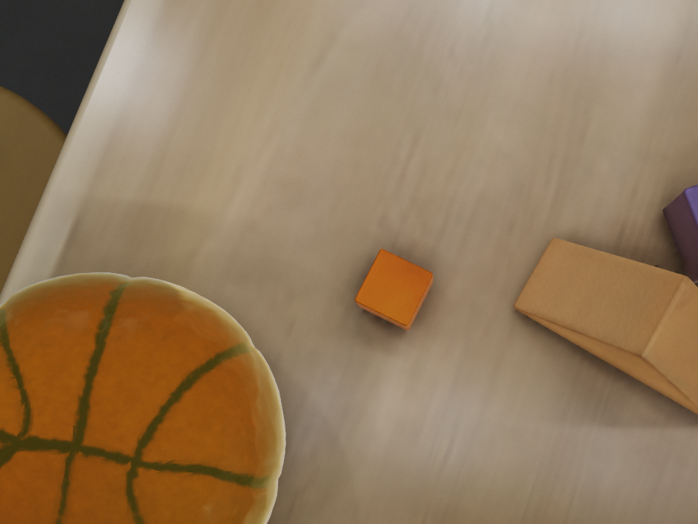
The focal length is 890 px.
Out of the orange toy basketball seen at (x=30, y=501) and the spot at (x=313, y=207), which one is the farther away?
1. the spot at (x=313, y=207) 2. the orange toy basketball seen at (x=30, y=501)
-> 1
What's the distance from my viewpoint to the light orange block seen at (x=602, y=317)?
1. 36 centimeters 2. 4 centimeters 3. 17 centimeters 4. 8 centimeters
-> 1
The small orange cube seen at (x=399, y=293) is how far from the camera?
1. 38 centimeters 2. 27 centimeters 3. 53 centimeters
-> 1
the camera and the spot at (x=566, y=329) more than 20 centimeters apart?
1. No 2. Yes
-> 2
